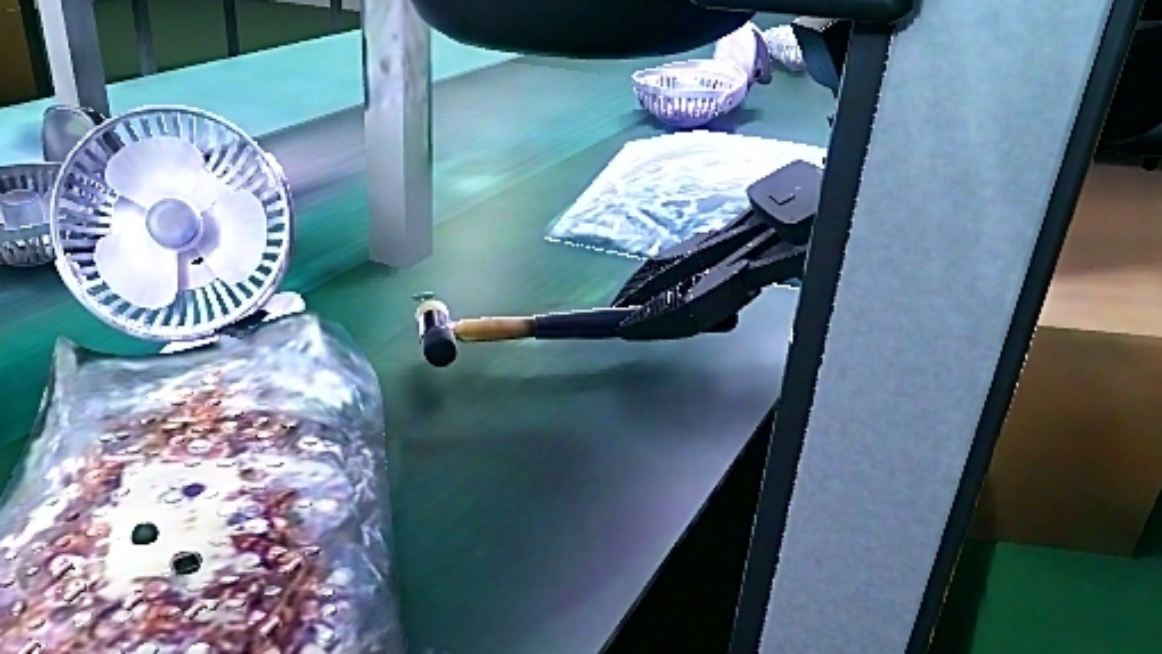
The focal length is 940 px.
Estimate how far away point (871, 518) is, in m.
0.451
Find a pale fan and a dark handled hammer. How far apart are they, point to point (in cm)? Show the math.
Pale fan: pixel (743, 44), depth ≈ 127.8 cm
Dark handled hammer: pixel (566, 327), depth ≈ 66.0 cm
Gap in the image plane ≈ 51.2 cm
Depth gap = 127.8 - 66.0 = 61.8 cm
Distance = √(gap in the image plane² + depth gap²) = √(51.2² + 61.8²) = 80.3 cm
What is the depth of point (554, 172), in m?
1.107
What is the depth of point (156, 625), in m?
0.438
